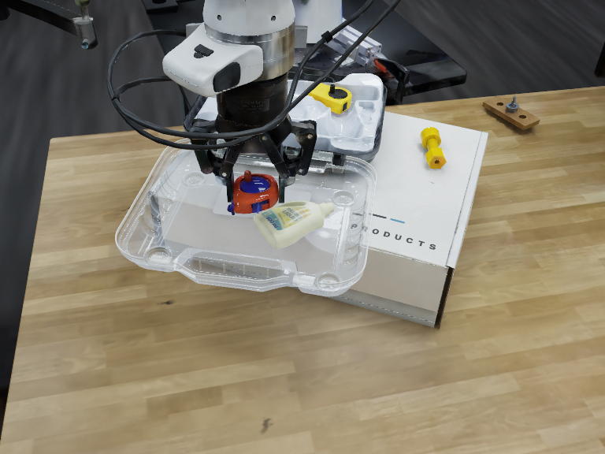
The direct distance between the bottle located at (277, 232) and the wooden block located at (517, 117) works out to 26 inches.
The direct distance between pixel (516, 318) and pixel (439, 65) works out to 28 inches.
The direct distance between pixel (97, 193) and pixel (476, 314) works out to 25 inches.
The direct distance between pixel (115, 194) and pixel (576, 293) works out to 28 inches.
